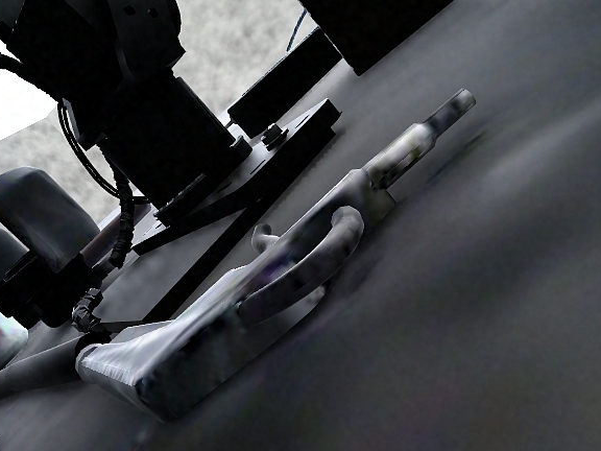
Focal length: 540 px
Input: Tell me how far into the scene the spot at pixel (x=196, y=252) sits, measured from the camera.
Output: 9.3 inches
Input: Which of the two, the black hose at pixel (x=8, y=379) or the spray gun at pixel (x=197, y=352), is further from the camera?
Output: The black hose
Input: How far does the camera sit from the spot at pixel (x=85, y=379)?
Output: 7.5 inches
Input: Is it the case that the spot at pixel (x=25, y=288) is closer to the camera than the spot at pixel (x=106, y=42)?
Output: No
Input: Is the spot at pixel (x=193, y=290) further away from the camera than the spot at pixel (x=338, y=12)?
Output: No
